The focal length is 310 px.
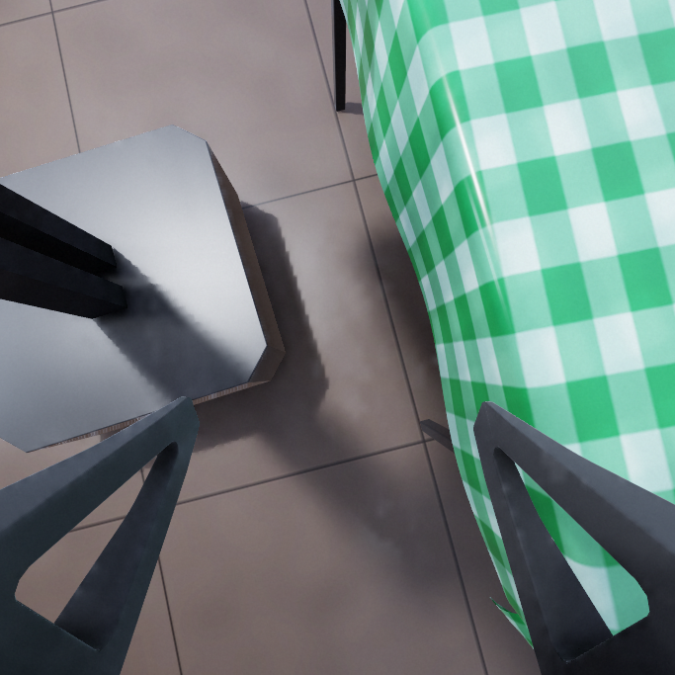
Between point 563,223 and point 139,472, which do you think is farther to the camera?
point 139,472

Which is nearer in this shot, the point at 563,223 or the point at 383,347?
the point at 563,223

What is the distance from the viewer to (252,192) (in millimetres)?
963

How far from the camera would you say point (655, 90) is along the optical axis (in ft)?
0.725

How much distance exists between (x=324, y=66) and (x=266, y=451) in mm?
1191

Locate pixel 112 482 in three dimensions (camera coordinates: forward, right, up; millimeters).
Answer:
(70, -52, -34)

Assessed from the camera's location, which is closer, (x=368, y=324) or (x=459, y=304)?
(x=459, y=304)

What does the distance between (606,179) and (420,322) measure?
69.9 centimetres

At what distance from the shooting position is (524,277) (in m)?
0.208

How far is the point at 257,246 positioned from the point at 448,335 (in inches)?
30.31

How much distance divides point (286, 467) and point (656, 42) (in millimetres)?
935

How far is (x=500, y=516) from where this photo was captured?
9.1 centimetres

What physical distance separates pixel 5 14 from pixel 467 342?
1768 mm

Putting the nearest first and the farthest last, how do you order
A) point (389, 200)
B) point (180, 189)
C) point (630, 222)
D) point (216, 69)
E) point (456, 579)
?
point (630, 222)
point (389, 200)
point (180, 189)
point (456, 579)
point (216, 69)

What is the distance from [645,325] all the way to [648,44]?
198 millimetres

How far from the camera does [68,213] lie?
0.694m

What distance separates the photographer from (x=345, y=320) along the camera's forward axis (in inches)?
35.87

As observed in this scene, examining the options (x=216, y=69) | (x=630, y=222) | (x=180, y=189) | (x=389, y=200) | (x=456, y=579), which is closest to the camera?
(x=630, y=222)

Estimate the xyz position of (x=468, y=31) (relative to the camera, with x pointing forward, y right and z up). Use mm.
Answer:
(230, 94, 217)

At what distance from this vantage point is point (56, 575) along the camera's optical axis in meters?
0.837

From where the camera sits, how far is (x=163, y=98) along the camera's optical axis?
1006mm

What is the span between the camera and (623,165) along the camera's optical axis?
0.214 m

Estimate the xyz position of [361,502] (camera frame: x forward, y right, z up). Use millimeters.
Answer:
(848, 67, -465)
